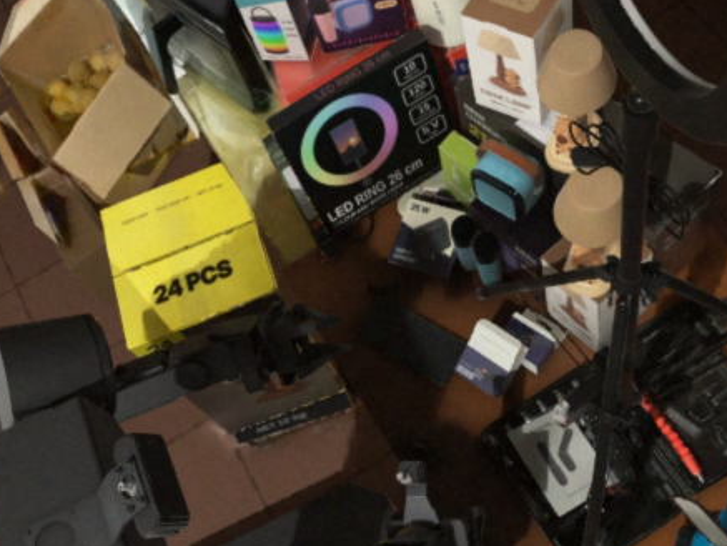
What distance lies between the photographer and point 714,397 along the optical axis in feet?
4.294

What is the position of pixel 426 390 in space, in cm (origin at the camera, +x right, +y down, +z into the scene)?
(9.4, 17.4, 142.2)

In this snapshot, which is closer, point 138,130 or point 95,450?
point 95,450

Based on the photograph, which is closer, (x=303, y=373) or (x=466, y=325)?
(x=303, y=373)

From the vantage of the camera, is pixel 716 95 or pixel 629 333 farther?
pixel 629 333

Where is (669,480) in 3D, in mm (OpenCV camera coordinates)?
(412, 279, 1273)

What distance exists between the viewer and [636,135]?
731 millimetres

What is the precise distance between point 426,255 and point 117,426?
2.034 feet

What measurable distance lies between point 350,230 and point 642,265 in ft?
2.218

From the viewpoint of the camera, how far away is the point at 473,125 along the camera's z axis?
4.679 ft

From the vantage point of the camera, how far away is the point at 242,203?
1971 millimetres

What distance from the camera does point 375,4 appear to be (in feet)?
4.622

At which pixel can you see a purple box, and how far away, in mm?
(363,5), 1410 mm

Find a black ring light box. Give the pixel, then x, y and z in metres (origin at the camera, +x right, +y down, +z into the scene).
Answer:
(363,153), at (0.001, -0.178, 1.456)

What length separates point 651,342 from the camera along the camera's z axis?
1.368 m

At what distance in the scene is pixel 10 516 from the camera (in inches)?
35.11

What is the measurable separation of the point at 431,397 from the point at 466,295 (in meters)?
0.170

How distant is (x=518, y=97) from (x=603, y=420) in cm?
46.6

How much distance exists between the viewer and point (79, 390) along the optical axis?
0.978 m

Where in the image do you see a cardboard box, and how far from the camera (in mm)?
(127, 130), 2463 mm
